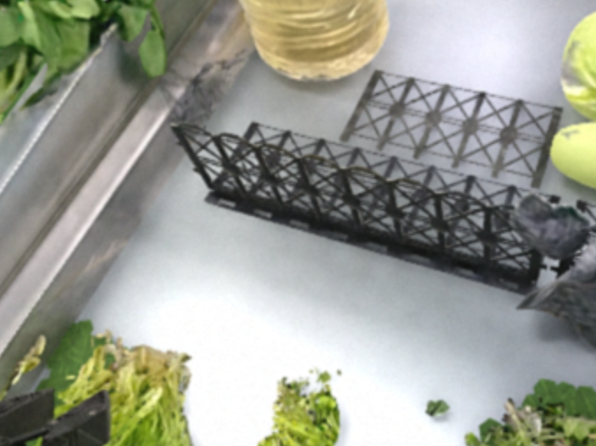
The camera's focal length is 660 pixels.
Input: From where this photo was taken, how far away is pixel (440, 109)? No need to be exact. Tell me briefly.
Output: Roughly 72 cm from the viewpoint.
Input: What is the true 3D distance from the black plastic lattice divider at (487, 267) to pixel (143, 32)? No need to be exact. Tell me briefly.
Output: Roughly 45 cm in a straight line.
Input: From where the camera stands, is pixel (196, 27) or the black plastic lattice divider at (487, 267) closer? Tell me briefly.
Output: The black plastic lattice divider at (487, 267) is the nearer one.
Input: Where along the depth axis is pixel (211, 90), counting from the camera? No need to be exact. Tell me briefly.
Output: I'd estimate 77 cm.
